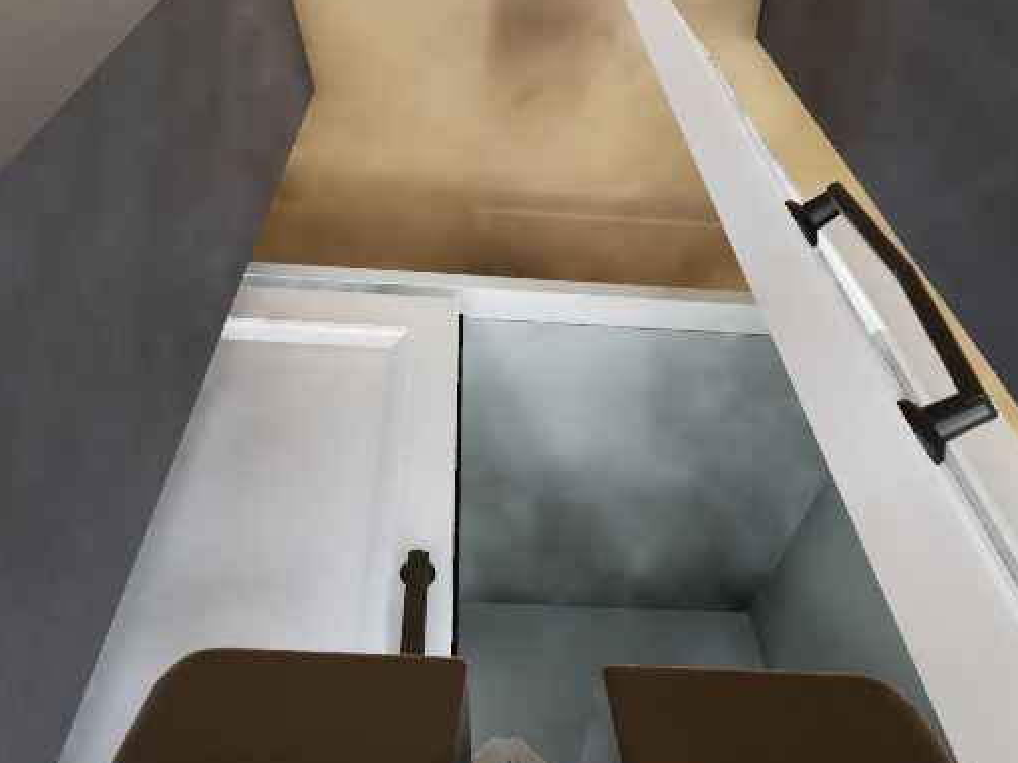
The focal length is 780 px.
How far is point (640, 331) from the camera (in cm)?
59.4
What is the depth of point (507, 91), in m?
0.653
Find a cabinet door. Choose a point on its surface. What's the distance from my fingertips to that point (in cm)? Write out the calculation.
Where the fingertips would meet: pixel (504, 755), depth ≈ 15.5 cm
Cabinet door: pixel (1010, 659), depth ≈ 13.2 cm
Ahead = object depth − fingertip depth = 13.2 − 15.5 = -2.3 cm
Right of the fingertips ≈ 8.5 cm
Down from the fingertips ≈ -2.6 cm
Total distance = √(ahead² + right² + down²) = √((-2.3)² + 8.5² + (-2.6)²) = 9.2 cm
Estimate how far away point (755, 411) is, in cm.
65.5
